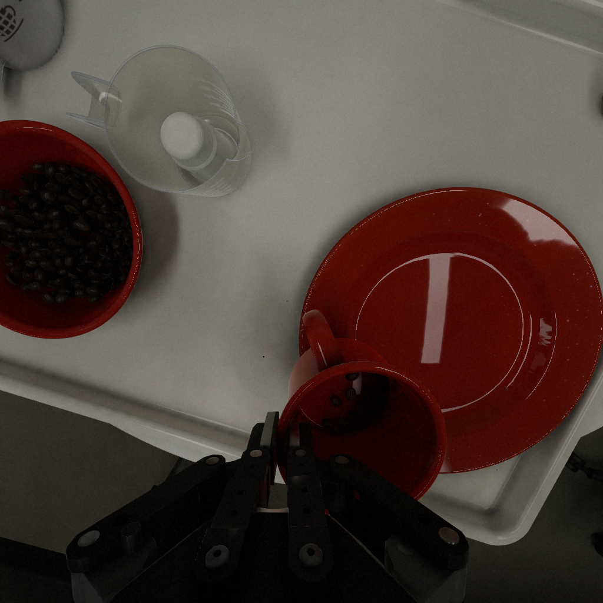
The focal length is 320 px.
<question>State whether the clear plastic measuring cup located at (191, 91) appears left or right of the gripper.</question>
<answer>left</answer>
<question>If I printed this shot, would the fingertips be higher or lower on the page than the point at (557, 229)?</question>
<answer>lower</answer>
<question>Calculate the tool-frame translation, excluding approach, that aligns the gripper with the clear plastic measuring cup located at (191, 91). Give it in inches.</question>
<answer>left by 2.8, up by 8.6</answer>
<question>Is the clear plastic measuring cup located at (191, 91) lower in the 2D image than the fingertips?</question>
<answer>no</answer>
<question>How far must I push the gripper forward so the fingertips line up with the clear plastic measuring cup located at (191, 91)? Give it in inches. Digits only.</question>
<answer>3.1</answer>
